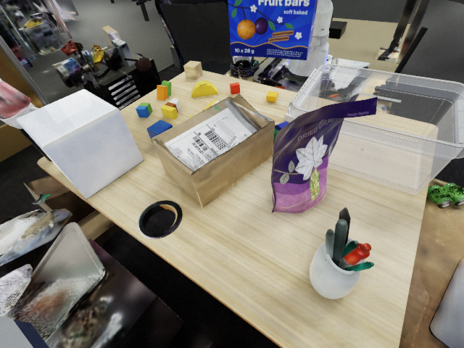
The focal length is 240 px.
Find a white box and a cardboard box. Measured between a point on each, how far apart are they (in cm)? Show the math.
White box: at (89, 153), depth ≈ 51.3 cm
Cardboard box: at (240, 140), depth ≈ 55.0 cm
Offset across the image ≈ 33.2 cm
Depth offset = 55.0 − 51.3 = 3.7 cm
Straight-line distance = √(offset across the image² + depth offset²) = √(33.2² + 3.7²) = 33.4 cm
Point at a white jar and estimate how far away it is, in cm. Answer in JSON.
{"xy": [322, 282], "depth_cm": 34.1}
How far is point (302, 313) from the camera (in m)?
0.365
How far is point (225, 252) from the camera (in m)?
0.442
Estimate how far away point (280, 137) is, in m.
0.321
